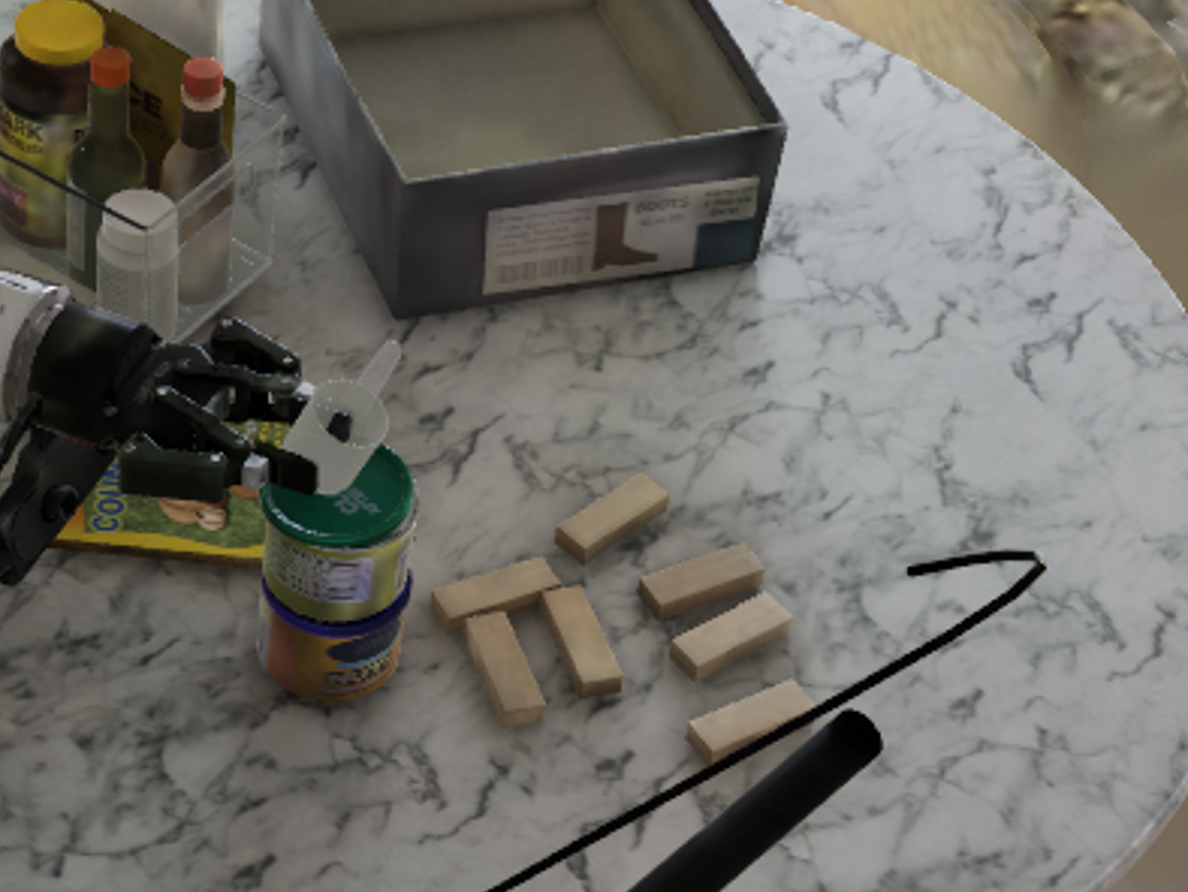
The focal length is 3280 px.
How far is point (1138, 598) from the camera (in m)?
2.039
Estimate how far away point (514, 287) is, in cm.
217.3
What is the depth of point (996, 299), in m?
2.241
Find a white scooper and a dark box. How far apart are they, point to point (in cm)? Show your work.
White scooper: pixel (339, 468), depth ≈ 179.6 cm
Dark box: pixel (456, 82), depth ≈ 235.3 cm
Offset in the image plane ≈ 24.8 cm
Depth offset = 235.3 − 179.6 = 55.7 cm
Distance = √(offset in the image plane² + depth offset²) = √(24.8² + 55.7²) = 61.0 cm
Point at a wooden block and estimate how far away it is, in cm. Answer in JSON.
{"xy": [562, 613], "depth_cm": 195.4}
